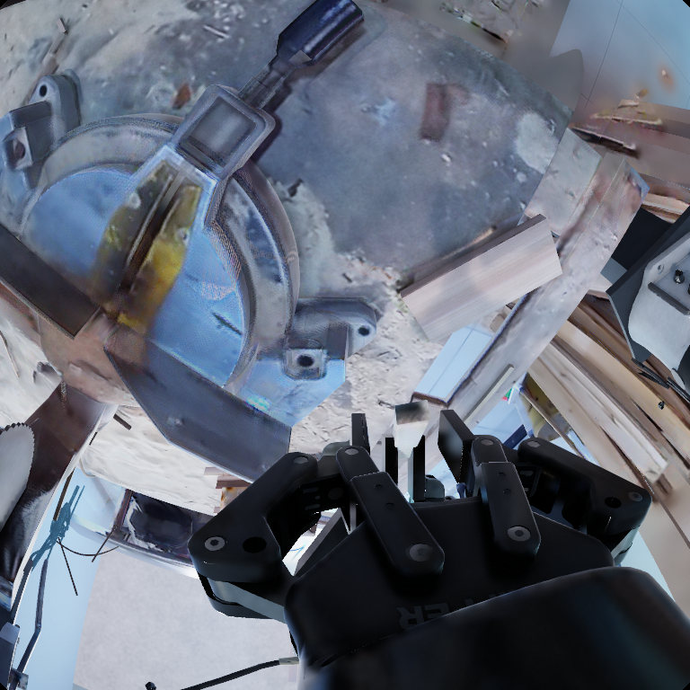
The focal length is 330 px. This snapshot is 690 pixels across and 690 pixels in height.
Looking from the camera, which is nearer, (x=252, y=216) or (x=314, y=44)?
(x=314, y=44)

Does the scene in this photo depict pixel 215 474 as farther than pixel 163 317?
Yes

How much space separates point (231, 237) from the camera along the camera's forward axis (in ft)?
0.82

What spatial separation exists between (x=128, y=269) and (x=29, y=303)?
10.3cm

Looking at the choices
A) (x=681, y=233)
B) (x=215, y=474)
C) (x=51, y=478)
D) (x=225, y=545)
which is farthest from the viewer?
(x=215, y=474)

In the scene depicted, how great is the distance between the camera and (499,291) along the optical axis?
323 mm

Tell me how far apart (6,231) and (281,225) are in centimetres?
28.9

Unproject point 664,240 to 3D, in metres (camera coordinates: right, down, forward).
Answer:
(0.411, -0.135, 0.272)

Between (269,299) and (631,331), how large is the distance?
48.2cm

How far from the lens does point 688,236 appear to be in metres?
0.25

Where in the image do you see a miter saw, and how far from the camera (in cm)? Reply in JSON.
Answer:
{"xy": [171, 227], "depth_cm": 21.3}

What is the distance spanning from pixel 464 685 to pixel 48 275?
36.5cm

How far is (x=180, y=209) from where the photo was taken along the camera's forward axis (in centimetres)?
20.5

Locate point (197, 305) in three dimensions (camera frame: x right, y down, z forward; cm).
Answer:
(-12.3, -3.3, 25.7)

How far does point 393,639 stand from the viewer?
1.23 inches

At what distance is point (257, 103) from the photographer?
0.598ft

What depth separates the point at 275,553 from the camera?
67 mm

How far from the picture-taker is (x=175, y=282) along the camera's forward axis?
0.24 meters
